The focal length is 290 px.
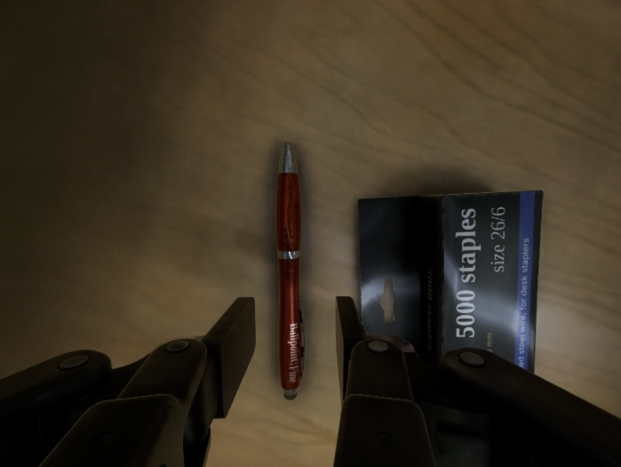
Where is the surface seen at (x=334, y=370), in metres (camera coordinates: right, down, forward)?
(0.014, 0.077, 0.159)

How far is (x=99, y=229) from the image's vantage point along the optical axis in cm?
15.9

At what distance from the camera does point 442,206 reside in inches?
4.51

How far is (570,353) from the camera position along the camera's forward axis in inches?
5.84

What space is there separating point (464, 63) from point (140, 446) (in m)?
0.175

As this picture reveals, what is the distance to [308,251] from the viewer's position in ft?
0.499

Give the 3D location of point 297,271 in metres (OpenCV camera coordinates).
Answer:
(-0.006, 0.019, 0.143)

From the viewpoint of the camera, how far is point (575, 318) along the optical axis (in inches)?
5.74

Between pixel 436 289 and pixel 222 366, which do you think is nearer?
pixel 222 366

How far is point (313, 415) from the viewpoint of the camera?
6.44 inches

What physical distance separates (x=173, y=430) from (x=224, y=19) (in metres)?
0.167

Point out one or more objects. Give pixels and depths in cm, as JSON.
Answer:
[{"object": "red pen", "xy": [287, 243], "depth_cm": 13.9}]

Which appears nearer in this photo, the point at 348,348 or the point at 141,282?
the point at 348,348

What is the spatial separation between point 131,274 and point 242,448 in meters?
0.120

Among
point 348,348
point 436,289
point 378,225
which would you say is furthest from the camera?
point 378,225

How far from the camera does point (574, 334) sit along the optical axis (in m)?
0.147

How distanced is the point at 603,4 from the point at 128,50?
0.228 meters

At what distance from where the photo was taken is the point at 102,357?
0.063 m
